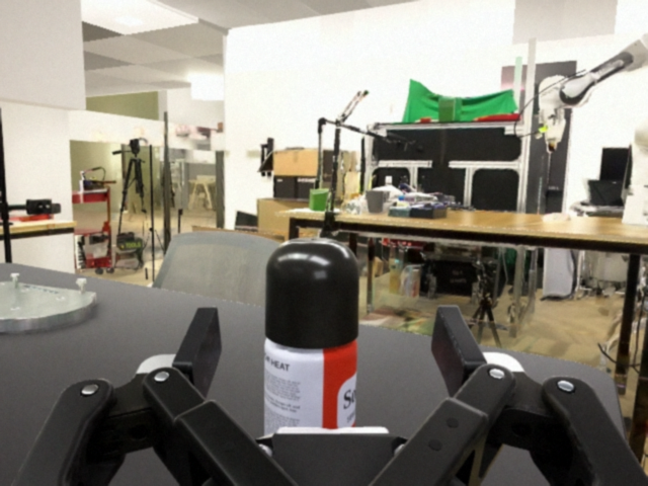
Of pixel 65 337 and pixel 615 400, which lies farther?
pixel 65 337

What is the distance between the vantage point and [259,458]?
10.8 cm

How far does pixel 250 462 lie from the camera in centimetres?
10.7

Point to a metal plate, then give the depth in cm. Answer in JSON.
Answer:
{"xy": [46, 314], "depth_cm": 68.2}

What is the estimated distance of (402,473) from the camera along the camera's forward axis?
104 millimetres

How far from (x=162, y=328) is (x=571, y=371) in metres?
0.551

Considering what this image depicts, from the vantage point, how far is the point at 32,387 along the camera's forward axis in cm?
49.9

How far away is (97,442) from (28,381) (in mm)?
467

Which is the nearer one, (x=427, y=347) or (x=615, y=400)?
(x=615, y=400)

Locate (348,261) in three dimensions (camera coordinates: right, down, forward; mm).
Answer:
(13, 10, 248)

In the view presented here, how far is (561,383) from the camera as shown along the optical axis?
0.445ft

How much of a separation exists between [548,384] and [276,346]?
5.77 inches

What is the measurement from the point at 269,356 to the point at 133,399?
0.120 metres

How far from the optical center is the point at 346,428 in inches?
4.99

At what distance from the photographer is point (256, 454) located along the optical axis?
0.109 metres

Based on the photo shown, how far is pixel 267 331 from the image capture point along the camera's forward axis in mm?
256

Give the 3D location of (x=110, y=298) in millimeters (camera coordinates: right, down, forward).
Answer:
(-385, 100, 855)

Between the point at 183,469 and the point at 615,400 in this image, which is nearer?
the point at 183,469
